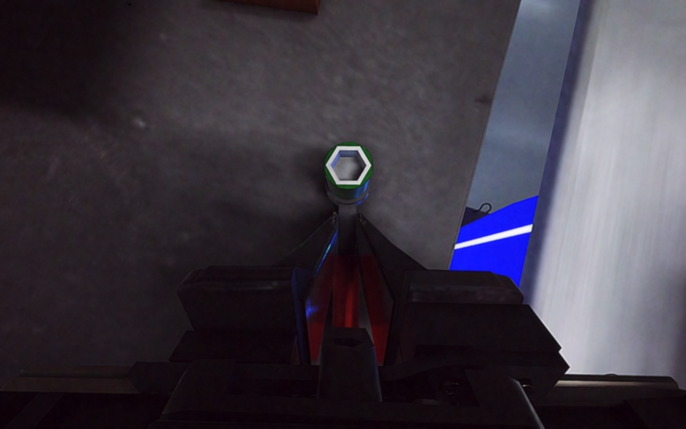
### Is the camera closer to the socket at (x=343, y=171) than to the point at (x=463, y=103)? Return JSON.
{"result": true}

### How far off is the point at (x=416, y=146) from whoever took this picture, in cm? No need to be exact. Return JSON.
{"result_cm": 15}

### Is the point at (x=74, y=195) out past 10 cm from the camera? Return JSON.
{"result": true}

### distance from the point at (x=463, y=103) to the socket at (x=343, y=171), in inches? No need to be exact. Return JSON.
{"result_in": 4}

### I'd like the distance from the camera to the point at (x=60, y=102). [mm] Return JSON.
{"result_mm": 160}

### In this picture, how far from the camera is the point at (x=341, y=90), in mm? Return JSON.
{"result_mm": 157}

